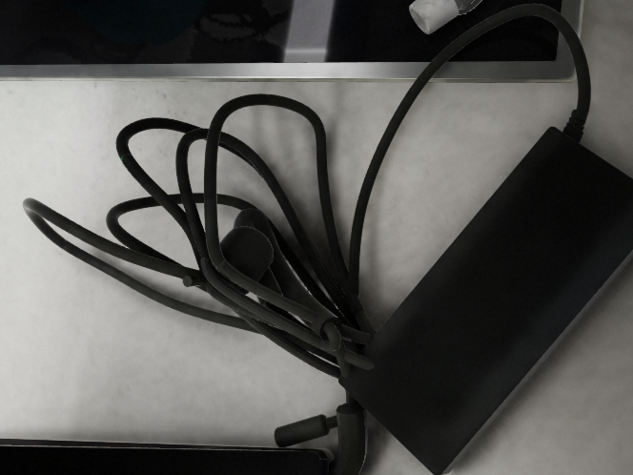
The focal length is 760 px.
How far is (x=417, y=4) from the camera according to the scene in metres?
0.41

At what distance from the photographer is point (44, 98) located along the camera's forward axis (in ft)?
1.74

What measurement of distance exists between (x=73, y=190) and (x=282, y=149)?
5.85 inches

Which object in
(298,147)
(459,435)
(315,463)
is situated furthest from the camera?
(298,147)

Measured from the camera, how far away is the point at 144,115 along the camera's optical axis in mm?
495

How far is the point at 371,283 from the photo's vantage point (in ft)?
1.36

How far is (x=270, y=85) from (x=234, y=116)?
0.096ft

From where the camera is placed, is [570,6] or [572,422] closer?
[572,422]

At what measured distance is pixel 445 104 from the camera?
0.42 m

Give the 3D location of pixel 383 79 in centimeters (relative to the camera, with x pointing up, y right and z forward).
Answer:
(9.1, 3.9, 43.7)

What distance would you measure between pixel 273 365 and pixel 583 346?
166 millimetres

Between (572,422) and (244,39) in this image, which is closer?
(572,422)

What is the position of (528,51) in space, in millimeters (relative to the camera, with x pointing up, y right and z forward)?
(101, 115, 409)

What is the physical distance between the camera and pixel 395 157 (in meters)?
0.43

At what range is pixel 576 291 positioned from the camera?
350 millimetres

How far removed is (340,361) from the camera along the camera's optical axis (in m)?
0.38

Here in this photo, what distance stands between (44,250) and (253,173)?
153 millimetres
